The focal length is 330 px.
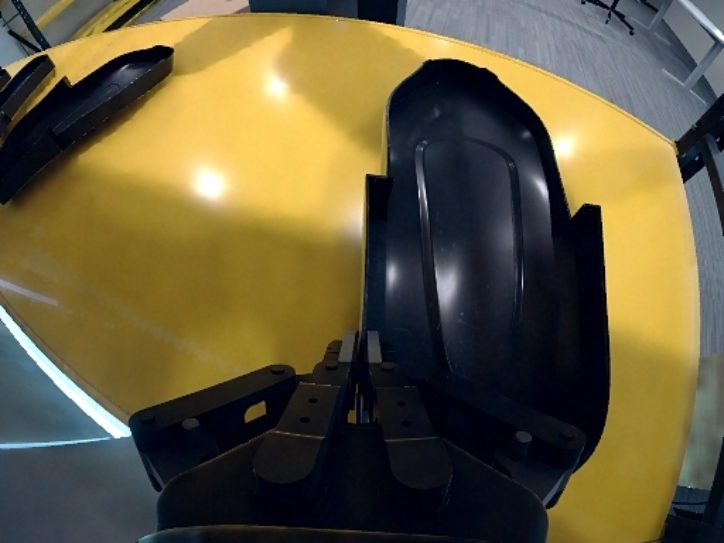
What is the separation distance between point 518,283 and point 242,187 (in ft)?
0.713

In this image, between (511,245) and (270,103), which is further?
(270,103)

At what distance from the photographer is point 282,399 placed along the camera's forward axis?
4.00 inches

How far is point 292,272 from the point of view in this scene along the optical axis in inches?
8.83

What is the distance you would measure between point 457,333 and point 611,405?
0.159m

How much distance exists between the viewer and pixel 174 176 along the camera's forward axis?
0.827 ft

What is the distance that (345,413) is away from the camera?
0.365 ft

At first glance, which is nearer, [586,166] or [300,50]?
[586,166]

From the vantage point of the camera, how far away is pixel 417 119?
0.231 meters

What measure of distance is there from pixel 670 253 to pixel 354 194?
1.086 feet

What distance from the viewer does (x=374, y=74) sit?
11.49 inches

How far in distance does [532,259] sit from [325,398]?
6.74 inches

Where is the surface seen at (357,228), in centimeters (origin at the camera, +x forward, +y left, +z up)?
(23.5, 0.4, 3.1)

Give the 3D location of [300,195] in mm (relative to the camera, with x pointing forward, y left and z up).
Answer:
(244, 47, 58)

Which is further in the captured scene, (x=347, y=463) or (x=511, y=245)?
(x=511, y=245)

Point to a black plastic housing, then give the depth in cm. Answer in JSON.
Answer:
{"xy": [86, 96], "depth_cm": 29.4}

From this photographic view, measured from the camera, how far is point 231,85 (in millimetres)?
290

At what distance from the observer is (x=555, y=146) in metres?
0.266
